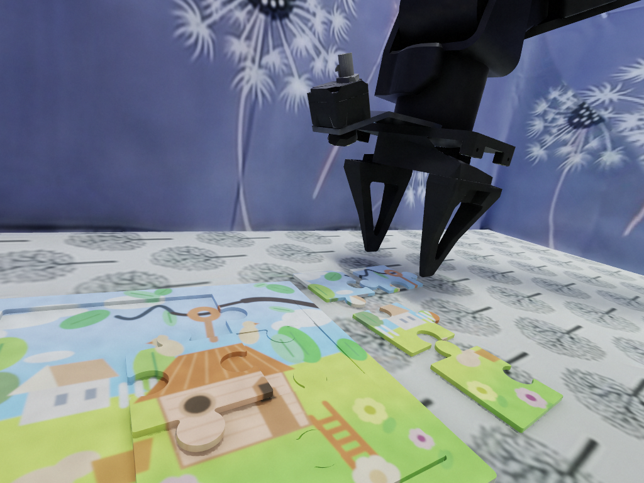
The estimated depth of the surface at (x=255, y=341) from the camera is 15cm.
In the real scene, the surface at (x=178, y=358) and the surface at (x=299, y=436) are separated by 5cm, point to point.
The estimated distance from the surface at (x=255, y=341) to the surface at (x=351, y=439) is 6cm.
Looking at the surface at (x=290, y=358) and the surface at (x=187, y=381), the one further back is the surface at (x=290, y=358).
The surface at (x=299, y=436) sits 10cm from the camera.
